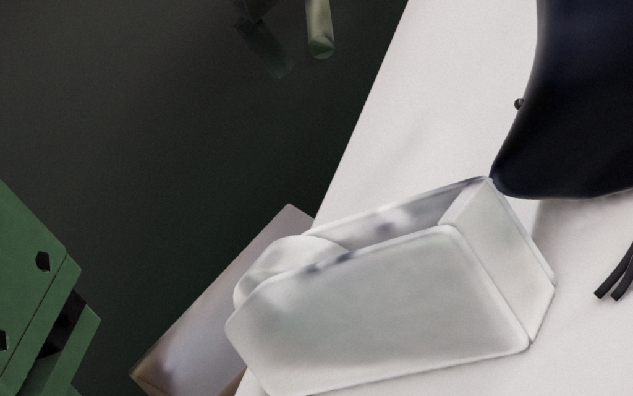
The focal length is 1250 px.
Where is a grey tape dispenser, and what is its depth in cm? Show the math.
Position in the image: (376, 307)
Endpoints: (232, 345), (539, 251)
Apparent span = √((539 - 232)² + (345 - 251)²) = 321 px
True span ≈ 24.9 cm
Depth = focal length × true span / apparent span = 1250 × 24.9 / 321 = 97.0 cm
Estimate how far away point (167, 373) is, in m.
1.976
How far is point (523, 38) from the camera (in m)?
1.193
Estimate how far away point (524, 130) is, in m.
0.880
